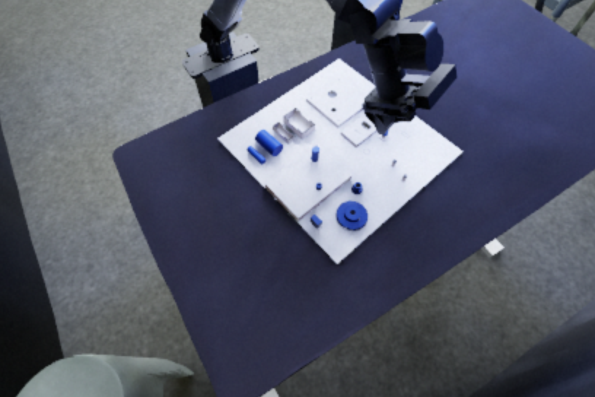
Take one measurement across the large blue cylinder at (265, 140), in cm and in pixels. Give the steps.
True size ≈ 6.4 cm
Opposite edges: (257, 133), (279, 152)
Size in the image = √((279 − 257)² + (152 − 133)²) = 29 px
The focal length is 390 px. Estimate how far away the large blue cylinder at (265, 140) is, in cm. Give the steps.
Depth = focal length × true size ÷ size in the image = 390 × 6.4 ÷ 29 = 86.1 cm
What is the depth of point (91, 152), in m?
2.04
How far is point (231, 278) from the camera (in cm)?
72.1
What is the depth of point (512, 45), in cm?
102.4
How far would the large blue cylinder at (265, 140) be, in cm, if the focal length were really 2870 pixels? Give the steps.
Depth = focal length × true size ÷ size in the image = 2870 × 6.4 ÷ 29 = 633.4 cm
